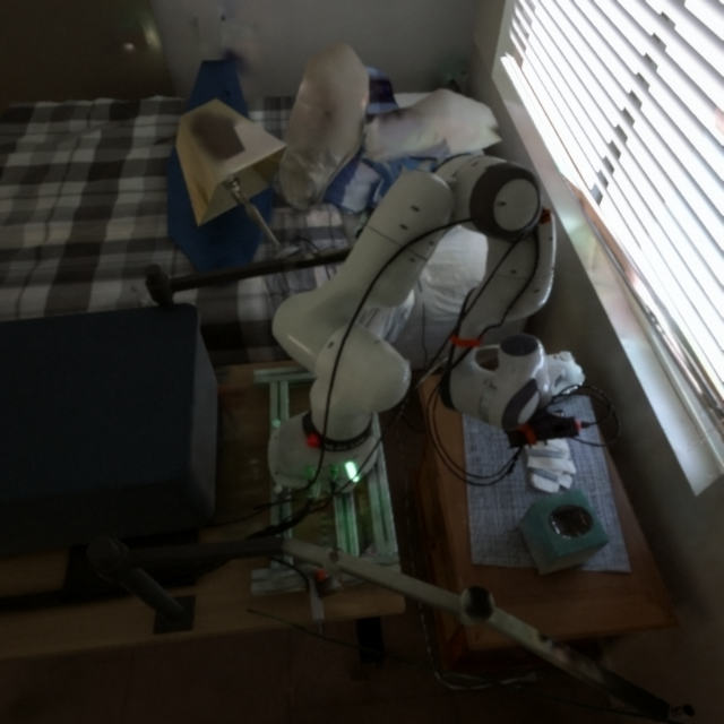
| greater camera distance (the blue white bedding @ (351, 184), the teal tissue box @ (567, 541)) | the blue white bedding |
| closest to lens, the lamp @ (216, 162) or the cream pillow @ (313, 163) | the lamp |
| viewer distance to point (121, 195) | 1.8 metres |
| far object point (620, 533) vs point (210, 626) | point (620, 533) |
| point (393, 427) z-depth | 2.0 metres |
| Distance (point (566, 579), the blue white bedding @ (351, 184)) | 1.3 metres |
